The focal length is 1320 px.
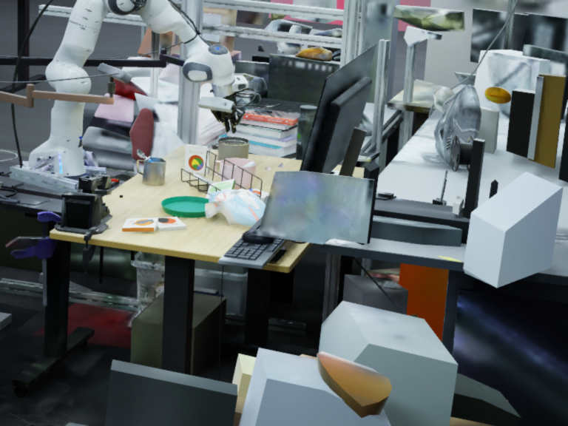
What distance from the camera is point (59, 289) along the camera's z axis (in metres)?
4.746

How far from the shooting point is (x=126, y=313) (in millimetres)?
5472

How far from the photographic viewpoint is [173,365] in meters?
4.163

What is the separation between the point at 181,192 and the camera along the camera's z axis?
4532 mm

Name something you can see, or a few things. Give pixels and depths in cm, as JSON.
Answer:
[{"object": "green plate", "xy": [193, 205], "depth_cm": 437.1}, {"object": "stacked book", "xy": [249, 127], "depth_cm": 526.5}, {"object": "black monitor", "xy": [336, 109], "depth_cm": 419.6}, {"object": "keyboard", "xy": [255, 259], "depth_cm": 374.0}]

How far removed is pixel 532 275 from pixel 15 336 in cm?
230.8

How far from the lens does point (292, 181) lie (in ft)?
12.382

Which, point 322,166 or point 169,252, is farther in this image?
point 322,166

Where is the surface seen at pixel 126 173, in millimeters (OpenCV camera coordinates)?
(-588, -147, 4928)

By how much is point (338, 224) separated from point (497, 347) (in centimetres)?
73.8

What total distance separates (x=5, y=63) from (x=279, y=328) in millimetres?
1510

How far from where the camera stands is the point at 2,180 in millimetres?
4640

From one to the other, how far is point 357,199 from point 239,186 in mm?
824

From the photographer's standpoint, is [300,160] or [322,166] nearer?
[322,166]

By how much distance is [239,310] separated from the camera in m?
5.412

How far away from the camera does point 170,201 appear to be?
14.379 feet

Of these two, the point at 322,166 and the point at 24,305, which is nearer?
the point at 322,166

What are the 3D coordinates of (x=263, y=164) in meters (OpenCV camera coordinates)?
(-0.076, -0.181, 4.957)
